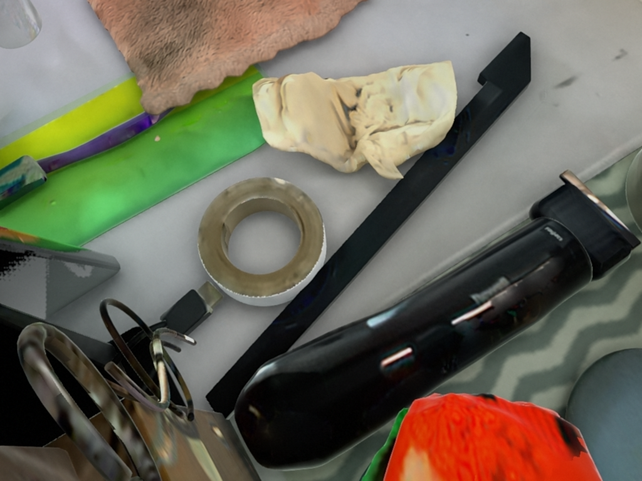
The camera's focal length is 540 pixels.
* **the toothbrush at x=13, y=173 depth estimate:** 0.255 metres
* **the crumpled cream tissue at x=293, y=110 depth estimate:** 0.245 metres
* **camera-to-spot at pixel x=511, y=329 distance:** 0.212 metres
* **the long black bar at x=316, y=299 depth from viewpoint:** 0.236 metres
